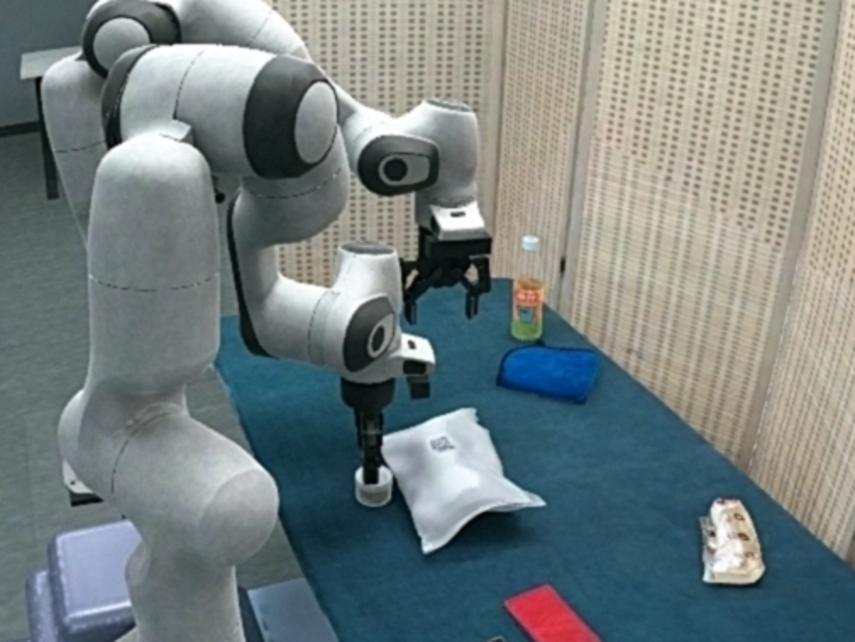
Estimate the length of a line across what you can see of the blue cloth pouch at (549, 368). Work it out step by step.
Actual size ≈ 17.5 cm
Endpoints: (501, 361), (595, 376)
Size in pixels = √((595 − 501)² + (376 − 361)²) = 95 px
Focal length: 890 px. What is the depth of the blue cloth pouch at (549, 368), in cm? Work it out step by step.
Depth = focal length × actual size ÷ size in pixels = 890 × 17.5 ÷ 95 = 163.9 cm
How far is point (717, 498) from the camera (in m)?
1.246
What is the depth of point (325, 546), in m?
1.200
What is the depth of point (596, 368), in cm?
161.5
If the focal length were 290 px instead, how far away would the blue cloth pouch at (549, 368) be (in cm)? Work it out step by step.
Depth = focal length × actual size ÷ size in pixels = 290 × 17.5 ÷ 95 = 53.4 cm
